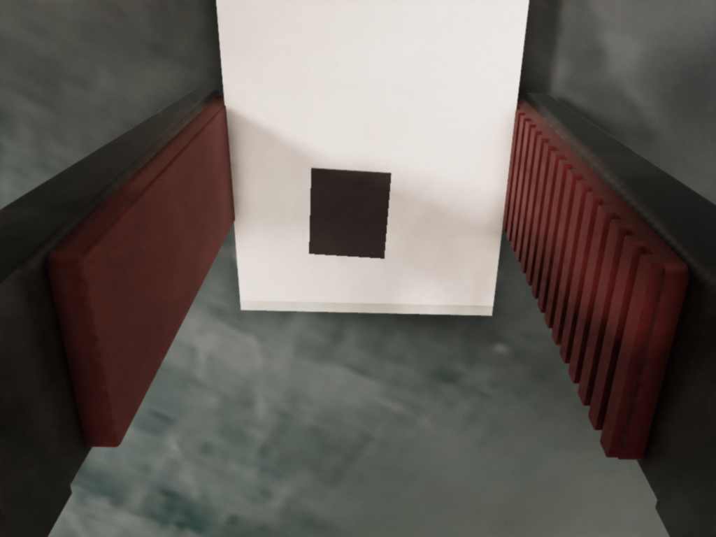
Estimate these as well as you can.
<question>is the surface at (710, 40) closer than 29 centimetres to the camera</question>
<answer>Yes</answer>
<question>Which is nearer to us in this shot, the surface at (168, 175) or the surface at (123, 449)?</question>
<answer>It looks like the surface at (168, 175) is nearer.</answer>
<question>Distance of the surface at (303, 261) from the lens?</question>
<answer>Maybe 12.4 centimetres.</answer>
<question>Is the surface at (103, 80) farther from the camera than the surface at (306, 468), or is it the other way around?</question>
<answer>The surface at (306, 468), I'd say.</answer>
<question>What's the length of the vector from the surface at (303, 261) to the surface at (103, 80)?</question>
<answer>That's roughly 5.7 centimetres.</answer>
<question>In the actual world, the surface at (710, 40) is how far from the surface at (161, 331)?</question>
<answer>Roughly 11.8 centimetres.</answer>
